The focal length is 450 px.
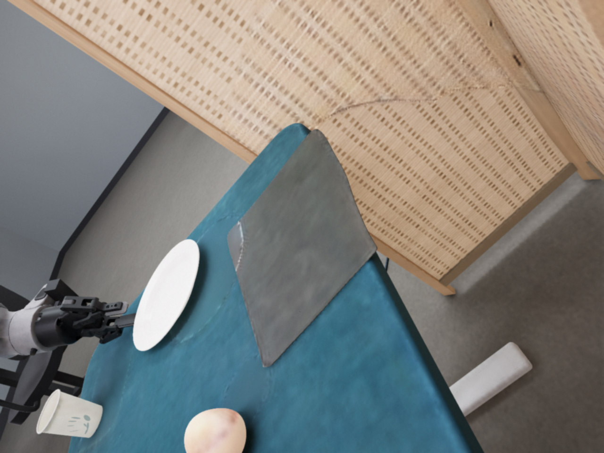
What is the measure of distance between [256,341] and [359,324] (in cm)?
16.1

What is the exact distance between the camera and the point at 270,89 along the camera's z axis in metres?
0.81

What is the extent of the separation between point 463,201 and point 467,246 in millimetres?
147

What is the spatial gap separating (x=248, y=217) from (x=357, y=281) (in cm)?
30.1

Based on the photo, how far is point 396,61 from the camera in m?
0.82

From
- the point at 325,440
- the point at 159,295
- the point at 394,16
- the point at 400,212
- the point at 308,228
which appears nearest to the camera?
the point at 325,440

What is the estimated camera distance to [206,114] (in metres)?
0.81

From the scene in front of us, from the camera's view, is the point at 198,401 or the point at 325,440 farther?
the point at 198,401

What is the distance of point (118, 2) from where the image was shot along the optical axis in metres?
0.68

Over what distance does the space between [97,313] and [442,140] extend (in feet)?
2.50

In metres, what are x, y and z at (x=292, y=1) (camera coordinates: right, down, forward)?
(-0.015, -0.366, 0.727)

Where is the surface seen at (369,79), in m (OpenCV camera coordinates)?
(0.125, -0.273, 0.835)

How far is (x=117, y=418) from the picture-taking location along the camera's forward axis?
73.0 centimetres

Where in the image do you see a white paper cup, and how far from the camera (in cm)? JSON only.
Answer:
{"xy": [61, 408], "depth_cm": 73.7}

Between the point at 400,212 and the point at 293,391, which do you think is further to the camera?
the point at 400,212

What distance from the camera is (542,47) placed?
606 millimetres

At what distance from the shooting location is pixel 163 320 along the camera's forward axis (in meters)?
0.76

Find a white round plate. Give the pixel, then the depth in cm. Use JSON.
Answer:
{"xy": [171, 286], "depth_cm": 80.8}

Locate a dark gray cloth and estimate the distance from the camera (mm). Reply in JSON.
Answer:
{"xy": [317, 222], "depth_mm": 553}

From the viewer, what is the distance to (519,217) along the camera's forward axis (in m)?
1.13
